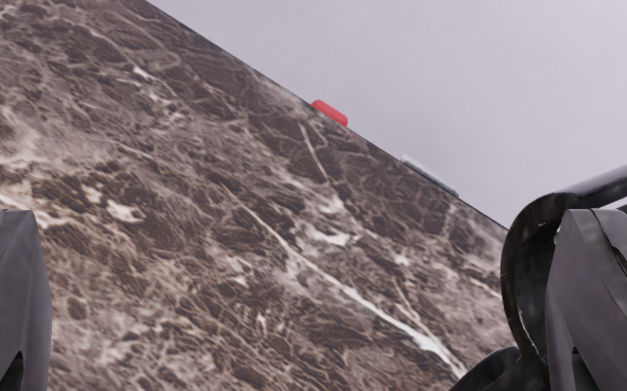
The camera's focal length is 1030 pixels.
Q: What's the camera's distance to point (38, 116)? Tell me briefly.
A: The camera is 45.3 cm from point (38, 116).
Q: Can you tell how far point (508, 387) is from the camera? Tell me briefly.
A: Approximately 17.8 cm.
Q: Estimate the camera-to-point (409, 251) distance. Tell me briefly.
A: 51.2 cm or so.
